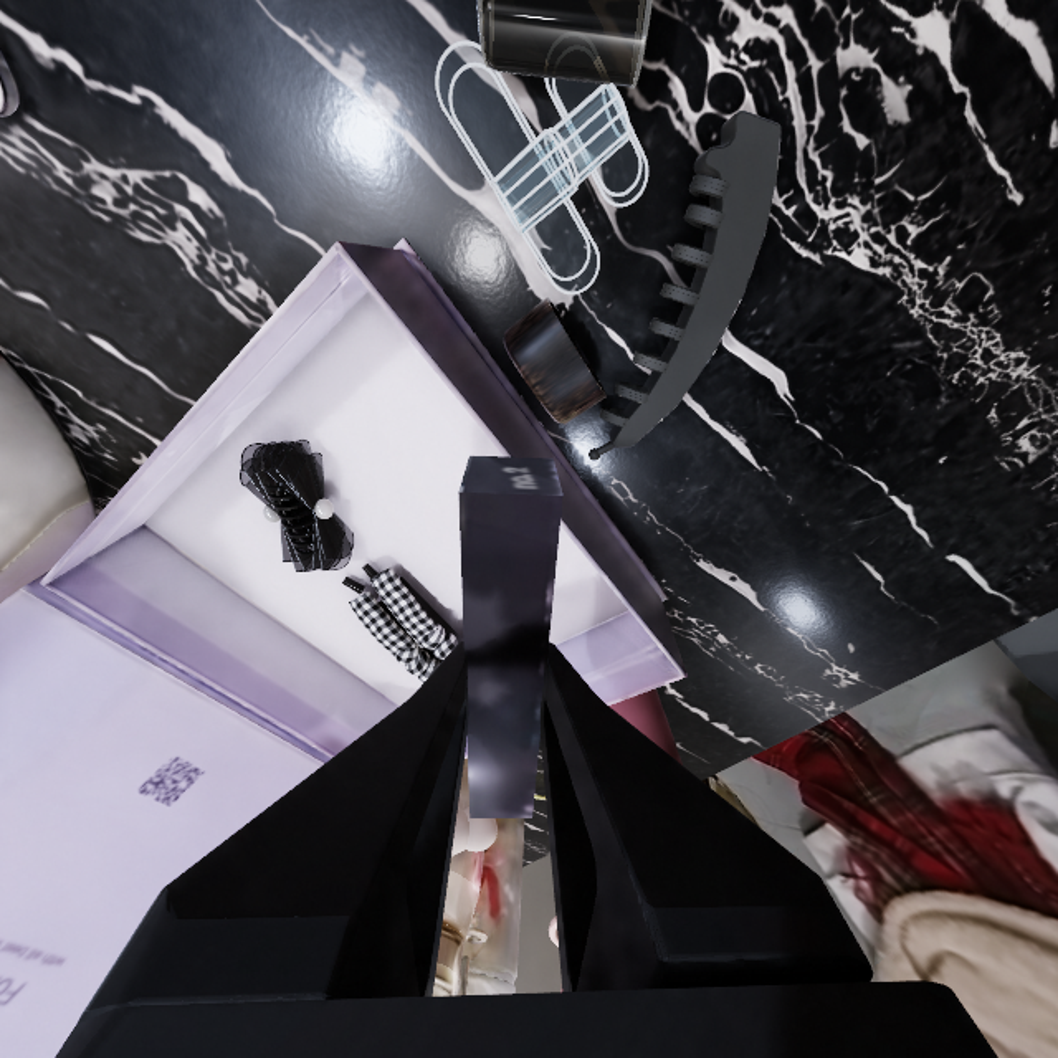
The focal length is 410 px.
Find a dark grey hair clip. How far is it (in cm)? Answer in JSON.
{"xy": [729, 219], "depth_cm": 14.4}
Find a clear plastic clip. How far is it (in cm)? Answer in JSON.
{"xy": [559, 237], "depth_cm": 15.8}
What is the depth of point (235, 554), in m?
0.252
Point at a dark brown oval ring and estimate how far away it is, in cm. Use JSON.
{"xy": [554, 366], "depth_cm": 15.3}
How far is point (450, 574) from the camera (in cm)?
25.2
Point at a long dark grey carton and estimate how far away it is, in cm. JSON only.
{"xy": [491, 539], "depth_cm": 8.4}
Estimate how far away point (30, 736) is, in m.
0.193
